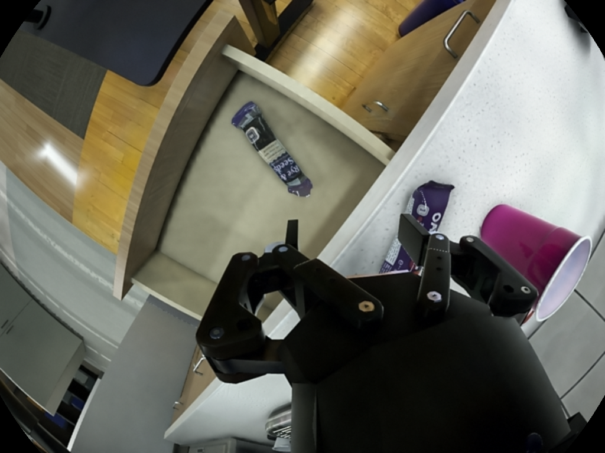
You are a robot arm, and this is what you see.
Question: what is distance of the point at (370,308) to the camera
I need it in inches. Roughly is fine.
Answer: approx. 3in

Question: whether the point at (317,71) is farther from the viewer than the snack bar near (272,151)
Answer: yes

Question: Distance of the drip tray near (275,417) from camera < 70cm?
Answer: yes

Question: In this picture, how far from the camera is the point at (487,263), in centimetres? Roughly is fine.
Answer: approx. 9cm

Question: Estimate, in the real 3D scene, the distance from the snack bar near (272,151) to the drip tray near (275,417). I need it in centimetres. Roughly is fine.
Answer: approx. 47cm

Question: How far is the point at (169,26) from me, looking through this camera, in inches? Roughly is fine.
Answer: approx. 7in

